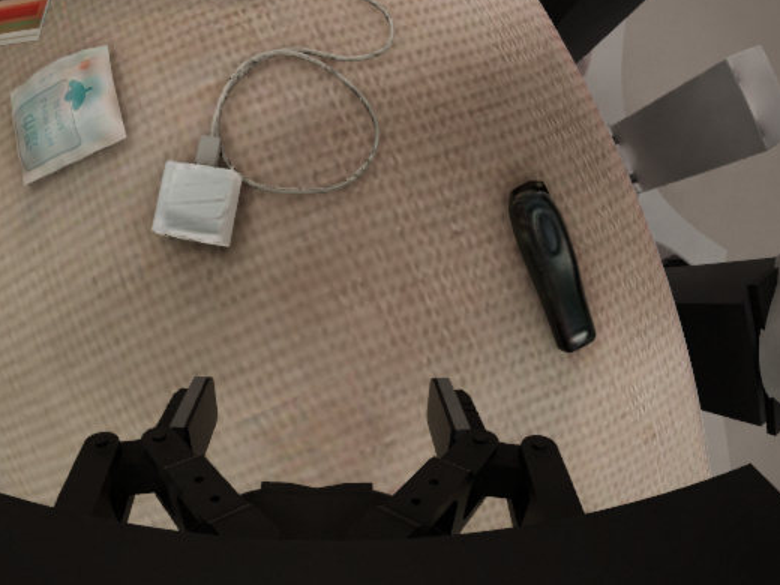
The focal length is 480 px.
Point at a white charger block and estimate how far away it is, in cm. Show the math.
Pixel: (212, 194)
Edges: (159, 195), (236, 209)
Size in the image = √((236 − 159)² + (209 − 195)²) = 78 px
Physical size ≈ 5.4 cm
Depth = focal length × physical size ÷ size in the image = 480 × 5.4 ÷ 78 = 33.2 cm
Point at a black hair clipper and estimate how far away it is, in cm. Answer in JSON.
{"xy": [536, 218], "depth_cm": 31.0}
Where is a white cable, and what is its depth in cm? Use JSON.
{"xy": [294, 50], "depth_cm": 34.6}
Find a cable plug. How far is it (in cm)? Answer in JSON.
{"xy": [209, 159], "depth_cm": 32.0}
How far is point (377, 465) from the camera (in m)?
0.314
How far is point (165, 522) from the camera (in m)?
0.303
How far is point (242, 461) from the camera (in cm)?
31.2
